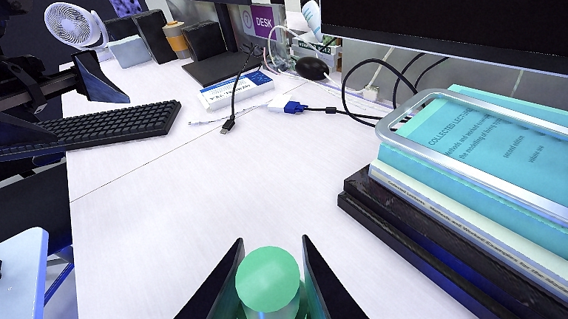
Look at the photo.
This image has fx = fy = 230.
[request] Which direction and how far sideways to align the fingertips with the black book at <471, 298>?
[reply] Estimate: 17.8 cm right.
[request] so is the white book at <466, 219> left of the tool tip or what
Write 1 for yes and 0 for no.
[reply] 0
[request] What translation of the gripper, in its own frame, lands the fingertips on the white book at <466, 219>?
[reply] Go 17.8 cm right, 6.5 cm down and 9.1 cm forward.
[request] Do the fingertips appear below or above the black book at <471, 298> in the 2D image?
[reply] In the 2D image, the fingertips are above the black book at <471, 298>.
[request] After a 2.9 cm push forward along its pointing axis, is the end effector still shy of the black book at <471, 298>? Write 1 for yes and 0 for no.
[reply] 1
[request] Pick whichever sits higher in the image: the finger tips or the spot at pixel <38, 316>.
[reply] In the image, the finger tips appear higher than the spot at pixel <38, 316>.
